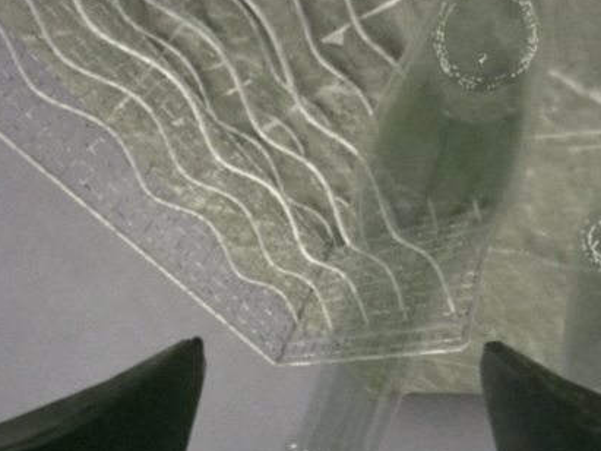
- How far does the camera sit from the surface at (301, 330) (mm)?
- 457 millimetres
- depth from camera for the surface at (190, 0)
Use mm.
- 364 millimetres
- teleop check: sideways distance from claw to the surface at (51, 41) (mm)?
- left by 169 millimetres
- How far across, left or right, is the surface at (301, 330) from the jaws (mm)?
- left by 49 millimetres
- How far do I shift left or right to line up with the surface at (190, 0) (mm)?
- left by 117 millimetres
